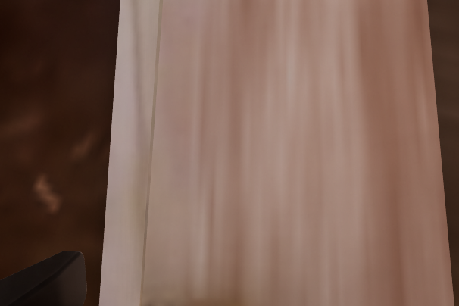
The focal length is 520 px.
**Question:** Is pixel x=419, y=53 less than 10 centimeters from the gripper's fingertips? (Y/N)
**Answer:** Y

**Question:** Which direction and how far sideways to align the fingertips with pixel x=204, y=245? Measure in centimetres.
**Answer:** 1.9 left

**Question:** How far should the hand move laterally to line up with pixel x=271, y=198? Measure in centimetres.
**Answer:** 0.3 left

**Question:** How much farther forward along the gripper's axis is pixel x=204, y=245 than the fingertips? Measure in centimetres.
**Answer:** 1.6

